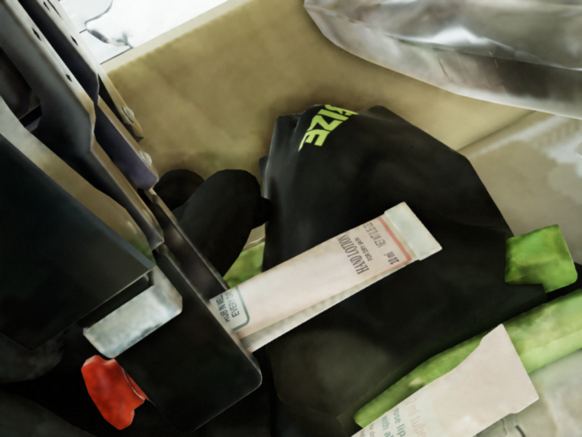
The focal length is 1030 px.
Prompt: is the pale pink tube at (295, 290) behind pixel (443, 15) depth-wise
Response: no

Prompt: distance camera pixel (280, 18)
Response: 32.3 cm

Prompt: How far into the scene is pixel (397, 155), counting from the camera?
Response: 28.7 cm

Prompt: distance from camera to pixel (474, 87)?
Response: 29.0 cm

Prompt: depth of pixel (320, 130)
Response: 29.0 cm

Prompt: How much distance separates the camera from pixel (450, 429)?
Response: 22.0 cm

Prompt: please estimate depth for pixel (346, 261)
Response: 22.4 cm

